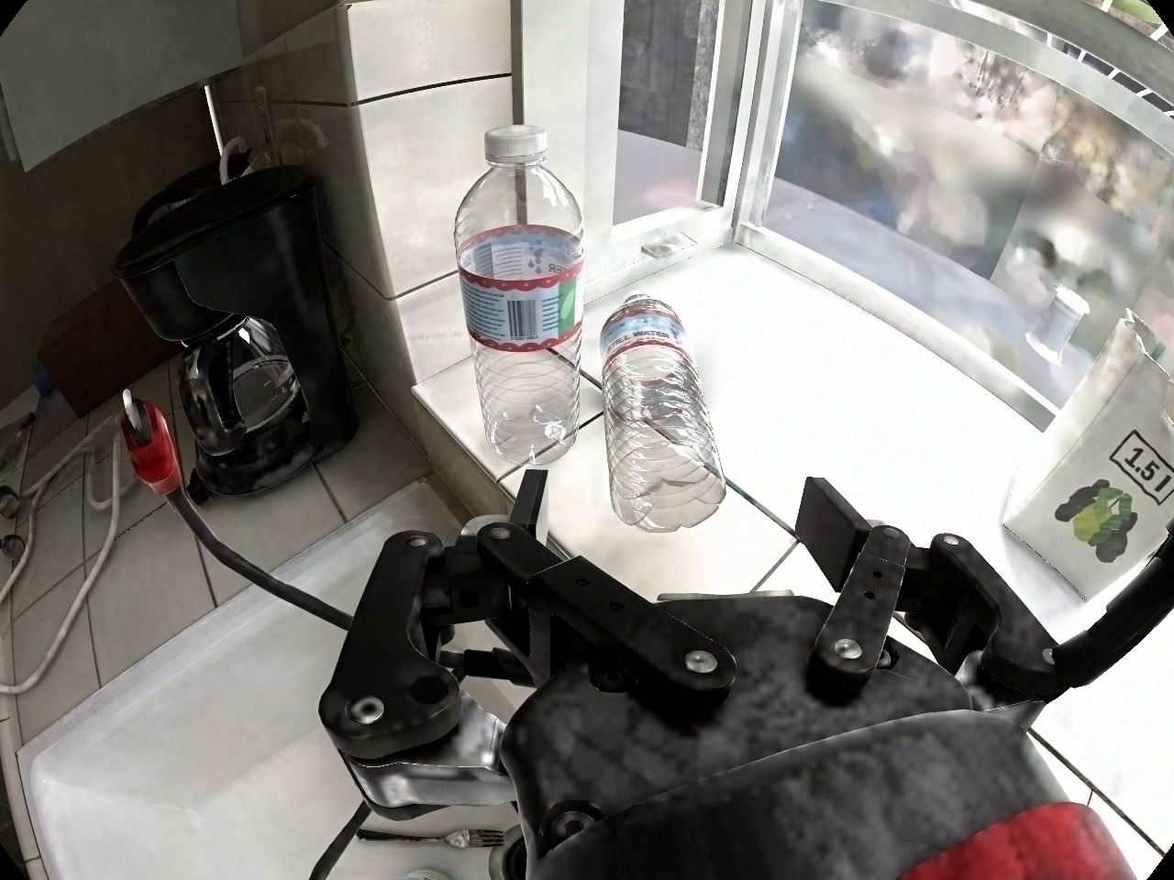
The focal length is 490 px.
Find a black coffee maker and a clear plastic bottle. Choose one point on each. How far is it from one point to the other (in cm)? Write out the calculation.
Black coffee maker: pixel (248, 218), depth: about 25.4 cm
Clear plastic bottle: pixel (660, 441), depth: about 24.5 cm
Difference in the image plane: about 30.7 cm
Depth difference = 25.4 - 24.5 = 0.9 cm
Straight-line distance = sqrt(difference in the image plane^2 + depth difference^2) = sqrt(30.7^2 + 0.9^2) = 30.7 cm
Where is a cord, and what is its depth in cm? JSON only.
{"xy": [51, 475], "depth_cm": 36.4}
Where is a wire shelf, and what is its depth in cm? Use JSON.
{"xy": [926, 10], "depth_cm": 20.1}
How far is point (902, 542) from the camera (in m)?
0.107
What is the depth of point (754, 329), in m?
0.423
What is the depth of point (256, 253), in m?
0.275
